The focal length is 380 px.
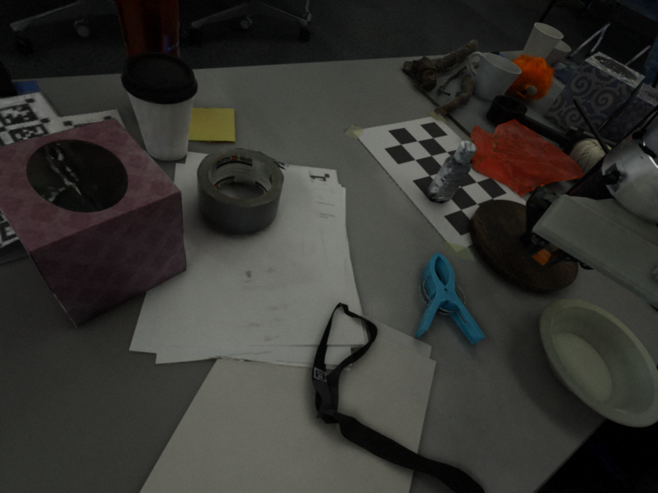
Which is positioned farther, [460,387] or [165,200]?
[460,387]

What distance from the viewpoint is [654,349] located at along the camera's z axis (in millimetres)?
531

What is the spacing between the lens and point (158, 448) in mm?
320

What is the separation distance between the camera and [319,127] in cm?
64.9

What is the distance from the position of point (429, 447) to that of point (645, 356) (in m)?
0.31

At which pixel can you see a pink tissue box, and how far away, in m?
[132, 218], 0.306 m

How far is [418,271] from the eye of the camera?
509 millimetres

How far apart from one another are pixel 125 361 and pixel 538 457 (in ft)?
1.39

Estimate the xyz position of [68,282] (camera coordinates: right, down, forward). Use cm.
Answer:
(-21.3, 3.0, 31.1)

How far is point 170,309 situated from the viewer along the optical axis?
1.285 feet

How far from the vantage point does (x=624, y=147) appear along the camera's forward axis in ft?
1.07

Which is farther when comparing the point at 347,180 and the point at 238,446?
the point at 347,180

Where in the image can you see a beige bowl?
[608, 369]

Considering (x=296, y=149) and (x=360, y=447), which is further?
(x=296, y=149)

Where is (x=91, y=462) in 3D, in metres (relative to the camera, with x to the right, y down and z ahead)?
(-0.189, 0.172, 0.303)

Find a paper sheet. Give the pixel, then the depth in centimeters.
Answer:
(148,314), 38.4 centimeters

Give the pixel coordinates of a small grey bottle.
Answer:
[457,173]

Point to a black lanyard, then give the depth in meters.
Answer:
(376, 443), 0.359 meters

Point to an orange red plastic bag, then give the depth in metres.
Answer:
(518, 147), 0.721 metres

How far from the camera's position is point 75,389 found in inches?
13.02

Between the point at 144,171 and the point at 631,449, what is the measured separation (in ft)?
4.29

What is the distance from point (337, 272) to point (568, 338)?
318mm

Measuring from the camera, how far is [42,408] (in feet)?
1.04
